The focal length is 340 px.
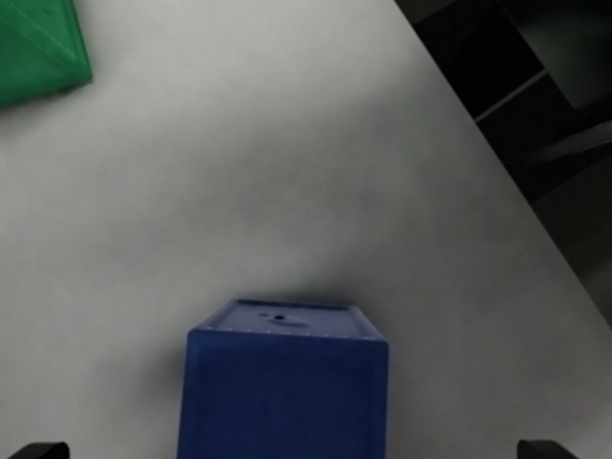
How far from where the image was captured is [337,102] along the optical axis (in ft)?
0.490

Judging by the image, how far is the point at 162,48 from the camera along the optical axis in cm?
14.9

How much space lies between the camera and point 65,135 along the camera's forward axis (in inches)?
5.81

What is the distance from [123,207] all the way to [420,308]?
13.5 centimetres

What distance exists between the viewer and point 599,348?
0.147 meters

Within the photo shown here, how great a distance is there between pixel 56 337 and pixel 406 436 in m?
0.151

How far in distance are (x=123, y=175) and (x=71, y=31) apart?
67mm

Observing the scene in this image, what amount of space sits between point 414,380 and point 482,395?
1.12 inches

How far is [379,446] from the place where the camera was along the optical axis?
0.091 m

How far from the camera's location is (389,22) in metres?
0.151

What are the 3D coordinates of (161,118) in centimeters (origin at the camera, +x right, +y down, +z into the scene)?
(-6.5, -5.0, 14.8)

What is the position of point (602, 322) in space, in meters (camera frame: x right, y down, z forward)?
(0.124, 0.038, 0.147)

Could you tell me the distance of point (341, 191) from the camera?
148mm

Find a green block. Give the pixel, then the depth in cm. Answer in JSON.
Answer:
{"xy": [26, 39], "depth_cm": 11.7}

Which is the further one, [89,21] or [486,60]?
[486,60]

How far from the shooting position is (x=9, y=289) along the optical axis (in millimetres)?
145
